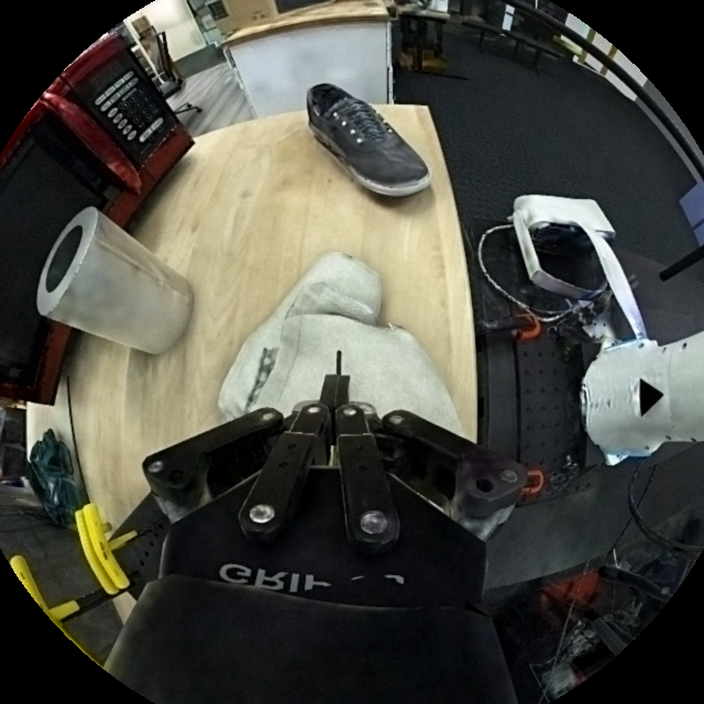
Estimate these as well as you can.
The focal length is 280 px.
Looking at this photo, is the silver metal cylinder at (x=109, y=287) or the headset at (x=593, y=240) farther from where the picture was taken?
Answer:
headset
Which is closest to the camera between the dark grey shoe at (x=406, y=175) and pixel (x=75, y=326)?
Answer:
pixel (x=75, y=326)
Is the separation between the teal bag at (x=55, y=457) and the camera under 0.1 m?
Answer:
No.
